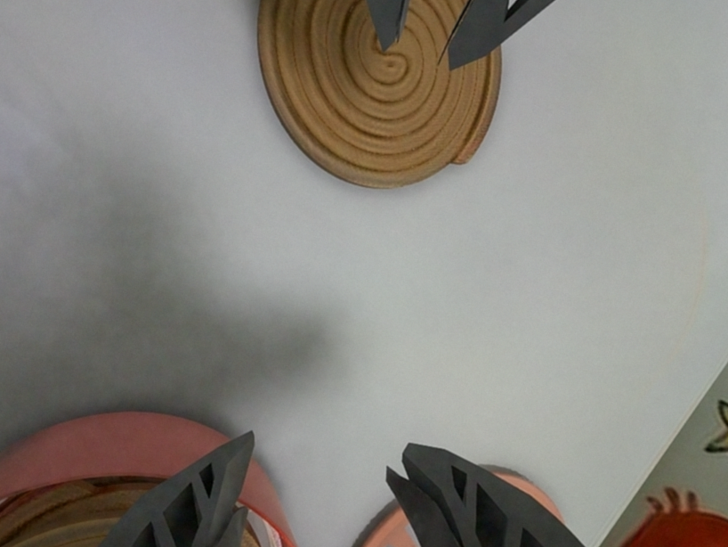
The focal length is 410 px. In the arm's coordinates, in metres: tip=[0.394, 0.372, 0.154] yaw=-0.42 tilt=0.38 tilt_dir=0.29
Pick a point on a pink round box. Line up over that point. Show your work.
Pink round box: pixel (86, 436)
Spot straight below the gripper: (272, 381)
Offset right in the picture: about -0.076 m
Offset up in the picture: about -0.006 m
Picture right, in the arm's axes = (cos(yaw), sin(yaw)) = (cos(-0.42), sin(-0.42)) = (0.913, -0.408)
Picture up, in the arm's axes = (-sin(yaw), cos(yaw)) = (0.408, 0.913)
Move = offset right * picture right + offset up * picture up = -0.076 * (0.913, -0.408) + (-0.006) * (0.408, 0.913) = (-0.072, 0.026) m
Target = tip + move = (0.394, 0.372) + (-0.072, 0.026) = (0.322, 0.398) m
Length of the move = sqrt((-0.072)^2 + 0.026^2) = 0.077 m
Already lined up (within 0.02 m)? 0.077 >= 0.02, so no
